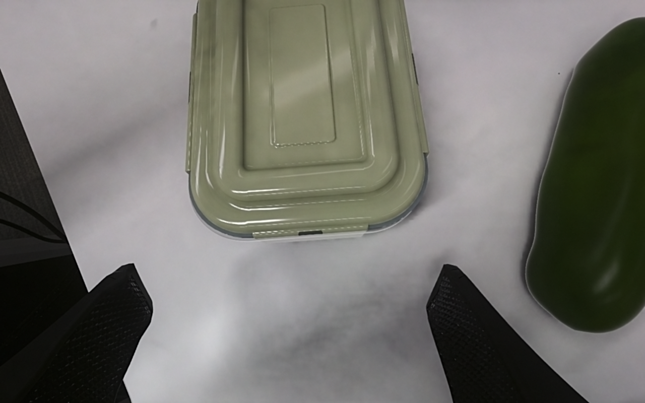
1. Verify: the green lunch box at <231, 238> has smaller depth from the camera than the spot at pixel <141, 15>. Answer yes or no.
yes
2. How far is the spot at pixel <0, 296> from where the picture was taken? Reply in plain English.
It's about 16.9 inches away.
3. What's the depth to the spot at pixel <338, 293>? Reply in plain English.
Around 6.4 inches.
